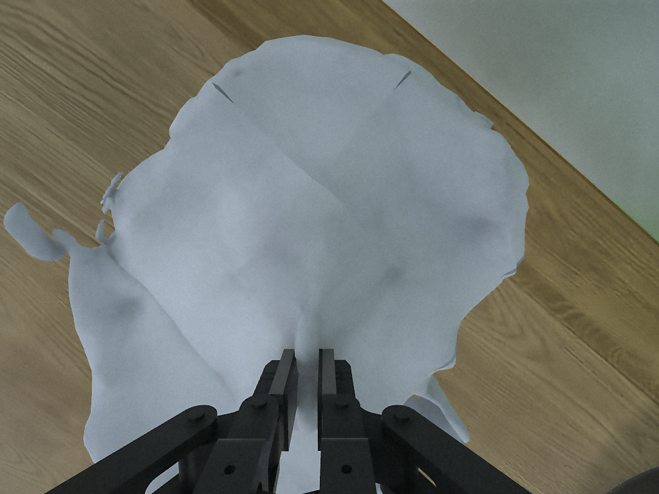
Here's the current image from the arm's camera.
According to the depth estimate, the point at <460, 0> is 20.9 cm from the camera.
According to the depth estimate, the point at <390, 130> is 15.4 cm from the camera.
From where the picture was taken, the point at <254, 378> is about 16.6 cm away.
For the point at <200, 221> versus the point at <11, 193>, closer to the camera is the point at <200, 221>.
